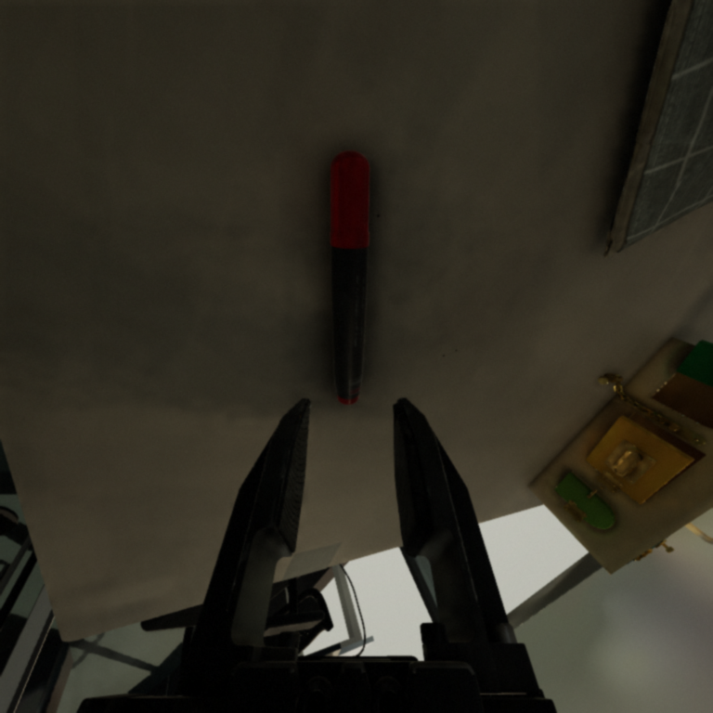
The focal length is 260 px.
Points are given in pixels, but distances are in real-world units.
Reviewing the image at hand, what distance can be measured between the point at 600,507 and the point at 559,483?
0.057 metres

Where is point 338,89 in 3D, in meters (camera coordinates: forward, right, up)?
(0.100, -0.007, 0.102)

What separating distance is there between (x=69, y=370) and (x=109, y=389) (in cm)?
1.6

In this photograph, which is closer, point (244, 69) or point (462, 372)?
point (244, 69)

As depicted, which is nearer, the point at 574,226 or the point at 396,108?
the point at 396,108

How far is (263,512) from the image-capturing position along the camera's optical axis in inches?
2.65

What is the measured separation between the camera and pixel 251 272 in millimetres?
123

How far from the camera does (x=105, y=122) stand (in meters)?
0.084

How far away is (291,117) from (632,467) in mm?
513

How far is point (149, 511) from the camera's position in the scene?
18.0 cm

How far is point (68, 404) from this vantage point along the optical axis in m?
0.125

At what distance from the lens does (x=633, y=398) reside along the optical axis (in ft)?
1.200

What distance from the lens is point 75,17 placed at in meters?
0.073

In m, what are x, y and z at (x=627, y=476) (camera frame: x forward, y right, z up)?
(0.354, 0.367, -0.163)

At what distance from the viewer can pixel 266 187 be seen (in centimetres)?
10.8

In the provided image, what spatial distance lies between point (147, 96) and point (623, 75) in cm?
22.2

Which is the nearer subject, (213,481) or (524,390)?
(213,481)
